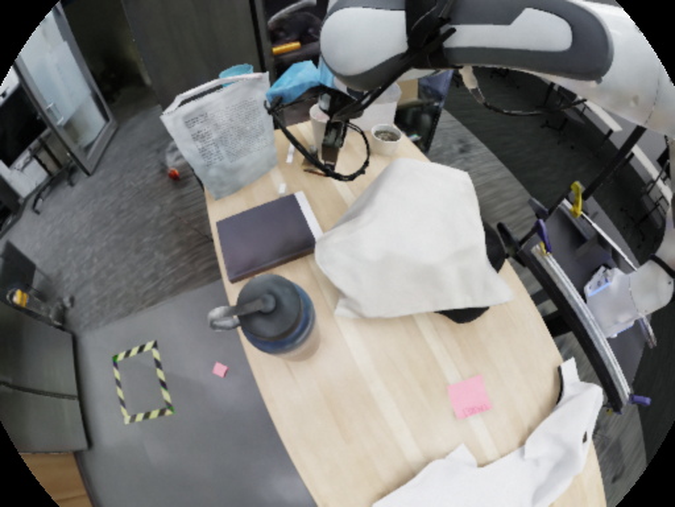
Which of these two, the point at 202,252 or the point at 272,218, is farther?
the point at 202,252

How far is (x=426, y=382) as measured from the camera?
0.402 meters

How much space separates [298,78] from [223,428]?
5.242 ft

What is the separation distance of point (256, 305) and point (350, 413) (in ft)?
0.901

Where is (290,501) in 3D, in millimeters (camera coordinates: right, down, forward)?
(-256, 1351, 942)

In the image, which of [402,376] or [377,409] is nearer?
[377,409]

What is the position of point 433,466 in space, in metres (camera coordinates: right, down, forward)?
(0.159, 0.353, 0.307)

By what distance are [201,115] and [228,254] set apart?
0.920ft

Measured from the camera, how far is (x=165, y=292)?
1513 mm

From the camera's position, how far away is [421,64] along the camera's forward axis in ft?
0.505

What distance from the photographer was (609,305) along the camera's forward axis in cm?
36.0

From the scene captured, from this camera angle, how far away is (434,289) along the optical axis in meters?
0.387

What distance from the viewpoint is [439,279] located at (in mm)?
376

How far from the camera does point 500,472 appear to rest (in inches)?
11.64

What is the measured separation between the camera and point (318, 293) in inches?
18.89

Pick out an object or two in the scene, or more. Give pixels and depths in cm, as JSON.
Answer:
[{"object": "pouch", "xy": [230, 145], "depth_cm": 48.4}, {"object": "dark flat box", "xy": [277, 226], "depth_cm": 52.3}, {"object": "white linen", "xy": [493, 486], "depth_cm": 28.0}, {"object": "off-white cloth", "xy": [393, 227], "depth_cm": 38.2}, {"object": "pink sticky note", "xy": [467, 405], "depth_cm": 37.4}, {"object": "dark water bottle", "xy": [261, 316], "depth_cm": 24.7}]

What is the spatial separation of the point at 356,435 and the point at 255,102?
65.3 centimetres

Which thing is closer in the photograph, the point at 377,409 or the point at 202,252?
the point at 377,409
